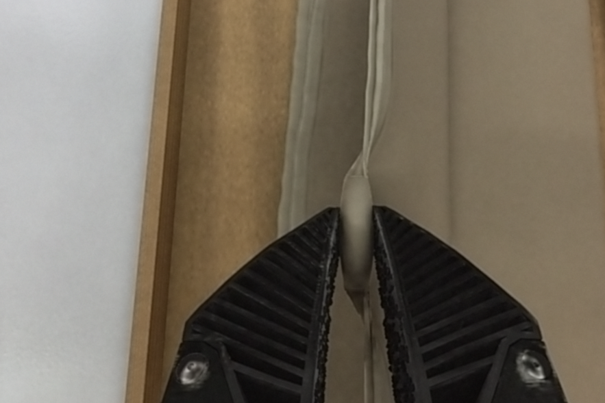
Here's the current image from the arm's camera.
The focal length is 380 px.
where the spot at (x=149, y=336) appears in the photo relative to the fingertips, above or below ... below
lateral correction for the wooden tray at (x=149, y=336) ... left 9.4 cm
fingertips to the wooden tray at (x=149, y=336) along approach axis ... 0.8 cm
